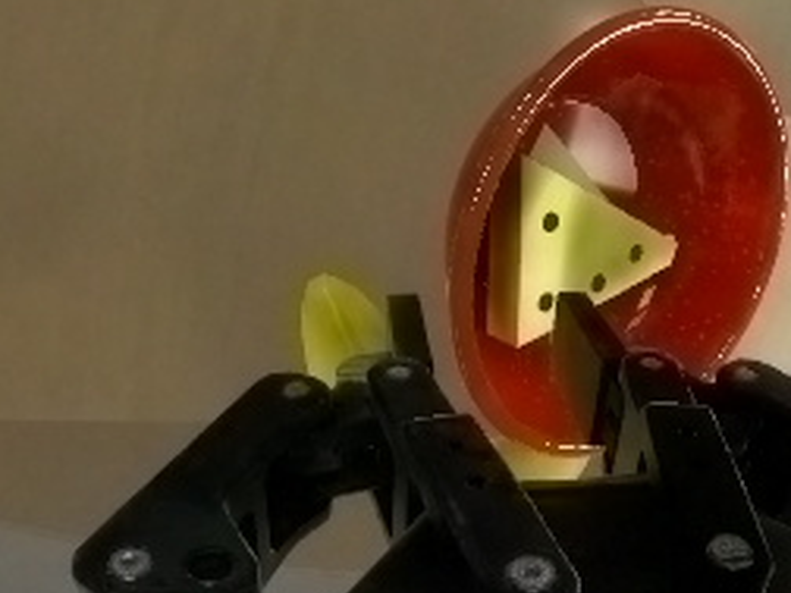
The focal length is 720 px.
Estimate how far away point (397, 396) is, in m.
0.117
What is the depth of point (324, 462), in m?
0.122
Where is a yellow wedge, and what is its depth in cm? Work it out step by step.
Position in the image: (528, 258)
Opposite edges: (513, 344), (597, 197)
Size in the image = sqrt((597 - 513)^2 + (344 - 197)^2) = 169 px
Actual size ≈ 6.0 cm
Distance from the camera = focal length * actual size / size in the image = 720 * 6.0 / 169 = 25.6 cm
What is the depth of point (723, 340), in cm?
26.8
